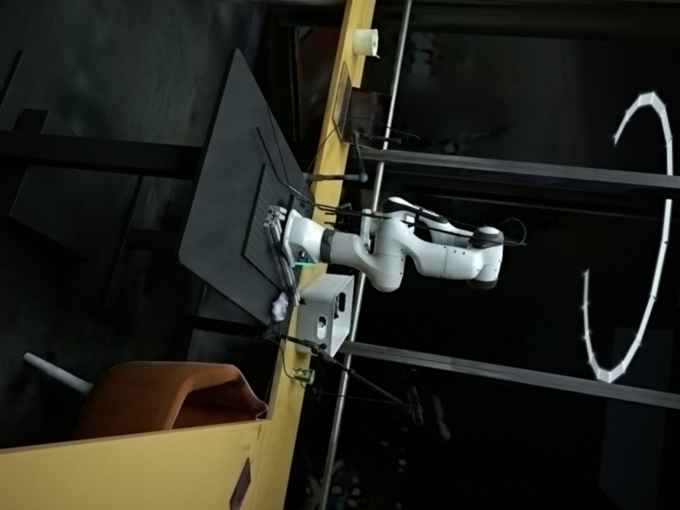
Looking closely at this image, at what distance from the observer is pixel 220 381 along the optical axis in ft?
5.86

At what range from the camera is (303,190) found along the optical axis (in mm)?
2268

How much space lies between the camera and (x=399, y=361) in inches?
107.96

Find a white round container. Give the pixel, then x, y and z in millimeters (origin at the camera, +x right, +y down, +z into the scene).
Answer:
(366, 42), at (126, -1021, 2773)

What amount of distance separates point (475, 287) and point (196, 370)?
958 mm

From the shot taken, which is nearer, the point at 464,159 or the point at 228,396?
the point at 228,396

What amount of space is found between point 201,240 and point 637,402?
2.08 meters

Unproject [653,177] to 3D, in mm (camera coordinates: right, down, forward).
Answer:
(1492, -368, 2739)

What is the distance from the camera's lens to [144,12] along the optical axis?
7.791ft

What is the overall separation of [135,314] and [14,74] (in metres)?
1.19

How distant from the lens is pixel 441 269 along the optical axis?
1.88m

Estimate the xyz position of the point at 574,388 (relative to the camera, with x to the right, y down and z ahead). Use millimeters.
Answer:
(1048, 596, 2579)

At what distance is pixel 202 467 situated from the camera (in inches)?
65.55

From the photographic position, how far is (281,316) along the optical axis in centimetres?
205.1

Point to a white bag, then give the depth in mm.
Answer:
(278, 314), 2026 mm

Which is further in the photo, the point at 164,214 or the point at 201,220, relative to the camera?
the point at 164,214

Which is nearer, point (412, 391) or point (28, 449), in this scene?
point (28, 449)

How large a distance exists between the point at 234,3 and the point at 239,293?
2097 mm

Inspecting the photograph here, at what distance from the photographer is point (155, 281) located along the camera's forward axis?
8.964ft
